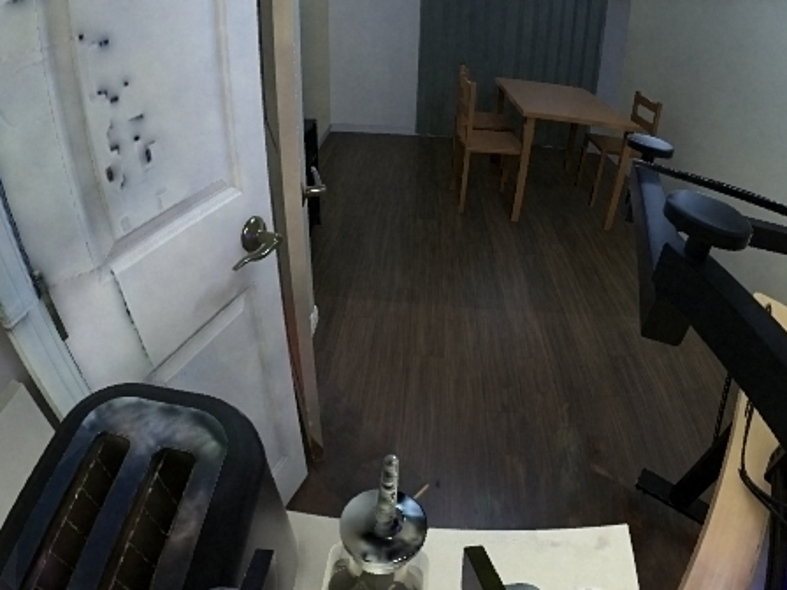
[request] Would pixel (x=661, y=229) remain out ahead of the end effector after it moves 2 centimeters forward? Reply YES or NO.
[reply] YES
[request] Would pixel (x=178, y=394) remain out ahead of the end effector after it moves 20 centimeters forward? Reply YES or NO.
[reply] NO
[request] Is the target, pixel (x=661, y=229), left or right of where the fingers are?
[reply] right
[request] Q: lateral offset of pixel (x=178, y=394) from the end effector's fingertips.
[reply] left 12.6 centimeters
